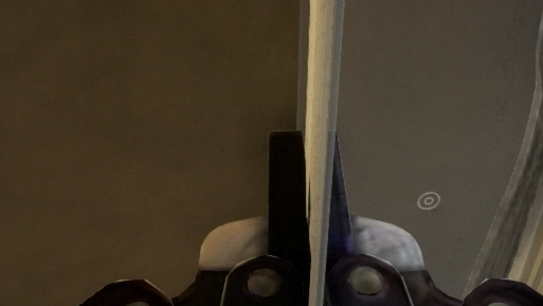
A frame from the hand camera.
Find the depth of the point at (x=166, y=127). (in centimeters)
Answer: Depth: 13.1 centimeters.
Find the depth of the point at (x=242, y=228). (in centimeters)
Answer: Depth: 9.8 centimeters.
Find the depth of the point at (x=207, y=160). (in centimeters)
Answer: Depth: 13.9 centimeters.
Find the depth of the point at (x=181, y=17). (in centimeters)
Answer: Depth: 11.4 centimeters.
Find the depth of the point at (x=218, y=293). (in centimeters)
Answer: Depth: 8.6 centimeters.
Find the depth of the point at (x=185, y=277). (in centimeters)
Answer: Depth: 16.5 centimeters.
